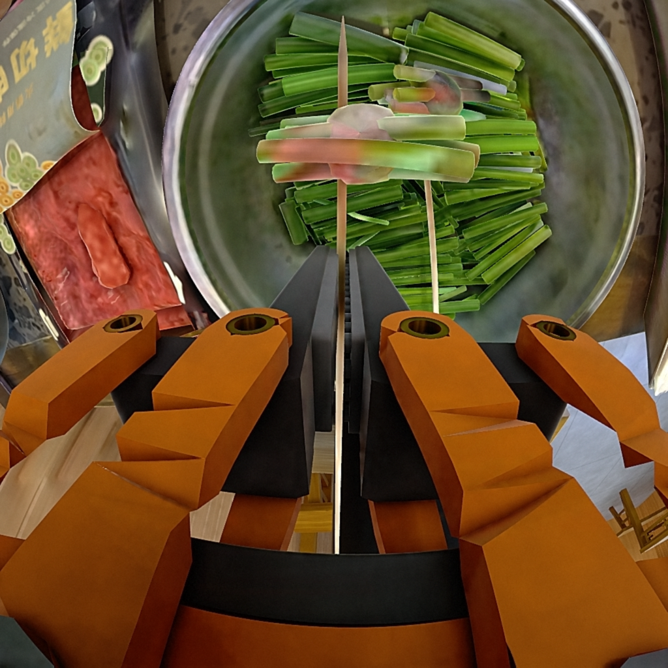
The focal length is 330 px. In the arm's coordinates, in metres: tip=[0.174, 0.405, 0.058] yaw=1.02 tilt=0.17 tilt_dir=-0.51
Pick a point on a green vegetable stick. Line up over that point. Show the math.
Green vegetable stick: pixel (309, 82)
Spot straight below the gripper: (342, 218)
Offset right in the image: about -0.014 m
Offset up in the image: about 0.069 m
Image right, in the arm's axes = (cos(yaw), sin(yaw)) = (cos(1.02), sin(1.02)) = (0.523, 0.852)
Image up, in the arm's axes = (-sin(yaw), cos(yaw)) = (-0.852, 0.523)
Move = offset right * image right + offset up * image up = -0.014 * (0.523, 0.852) + 0.069 * (-0.852, 0.523) = (-0.066, 0.024) m
Goal = tip + move = (0.174, 0.405) + (-0.066, 0.024) = (0.108, 0.429) m
Length of the move = sqrt((-0.066)^2 + 0.024^2) = 0.070 m
Lined up already (within 0.02 m)? 0.070 >= 0.02, so no
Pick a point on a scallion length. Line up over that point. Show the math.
Scallion length: pixel (466, 307)
Spot straight below the gripper: (342, 218)
Offset right in the image: about 0.073 m
Offset up in the image: about -0.046 m
Image right, in the arm's axes = (cos(yaw), sin(yaw)) = (cos(1.02), sin(1.02)) = (0.523, 0.852)
Image up, in the arm's axes = (-sin(yaw), cos(yaw)) = (-0.852, 0.523)
Move = offset right * image right + offset up * image up = 0.073 * (0.523, 0.852) + (-0.046) * (-0.852, 0.523) = (0.077, 0.038) m
Goal = tip + move = (0.174, 0.405) + (0.077, 0.038) = (0.251, 0.443) m
Length of the move = sqrt(0.077^2 + 0.038^2) = 0.086 m
Lined up already (within 0.02 m)? 0.086 >= 0.02, so no
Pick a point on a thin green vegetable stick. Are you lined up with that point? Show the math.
Thin green vegetable stick: pixel (475, 125)
Spot straight below the gripper: (342, 218)
Offset right in the image: about 0.059 m
Offset up in the image: about 0.054 m
Image right, in the arm's axes = (cos(yaw), sin(yaw)) = (cos(1.02), sin(1.02)) = (0.523, 0.852)
Image up, in the arm's axes = (-sin(yaw), cos(yaw)) = (-0.852, 0.523)
Move = offset right * image right + offset up * image up = 0.059 * (0.523, 0.852) + 0.054 * (-0.852, 0.523) = (-0.015, 0.079) m
Goal = tip + move = (0.174, 0.405) + (-0.015, 0.079) = (0.159, 0.484) m
Length of the move = sqrt((-0.015)^2 + 0.079^2) = 0.080 m
Lined up (within 0.02 m)? 0.080 >= 0.02, so no
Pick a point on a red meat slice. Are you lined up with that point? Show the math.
Red meat slice: pixel (96, 238)
Spot straight below the gripper: (342, 218)
Offset right in the image: about -0.143 m
Offset up in the image: about 0.004 m
Image right, in the arm's axes = (cos(yaw), sin(yaw)) = (cos(1.02), sin(1.02)) = (0.523, 0.852)
Image up, in the arm's axes = (-sin(yaw), cos(yaw)) = (-0.852, 0.523)
Move = offset right * image right + offset up * image up = -0.143 * (0.523, 0.852) + 0.004 * (-0.852, 0.523) = (-0.078, -0.120) m
Goal = tip + move = (0.174, 0.405) + (-0.078, -0.120) = (0.096, 0.285) m
Length of the move = sqrt((-0.078)^2 + (-0.120)^2) = 0.143 m
Lined up (within 0.02 m)? 0.143 >= 0.02, so no
